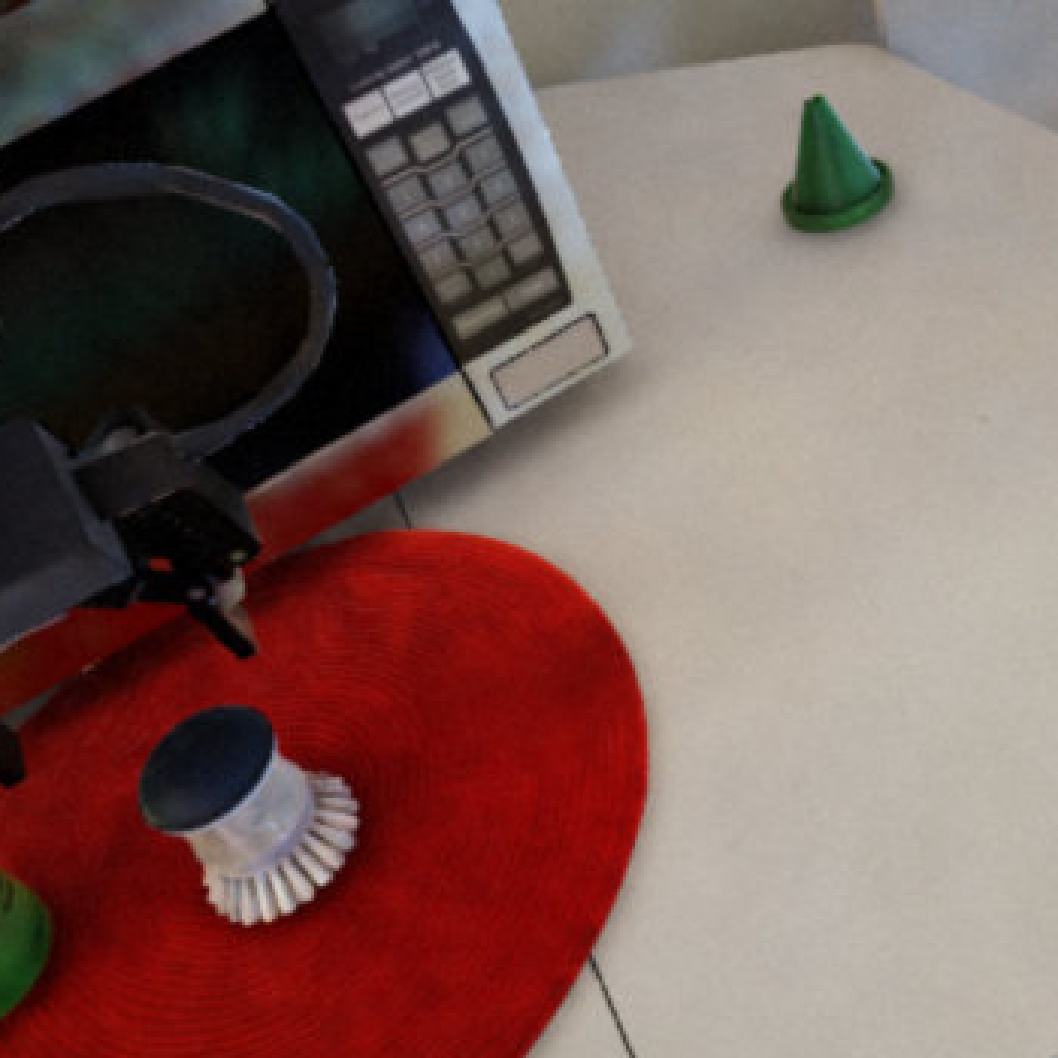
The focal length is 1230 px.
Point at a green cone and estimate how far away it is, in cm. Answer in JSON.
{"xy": [829, 152], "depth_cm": 72.2}
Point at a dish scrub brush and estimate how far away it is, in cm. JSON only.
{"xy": [240, 796], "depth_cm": 46.6}
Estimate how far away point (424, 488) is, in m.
0.691
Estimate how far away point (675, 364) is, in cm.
69.6
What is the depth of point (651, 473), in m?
0.635
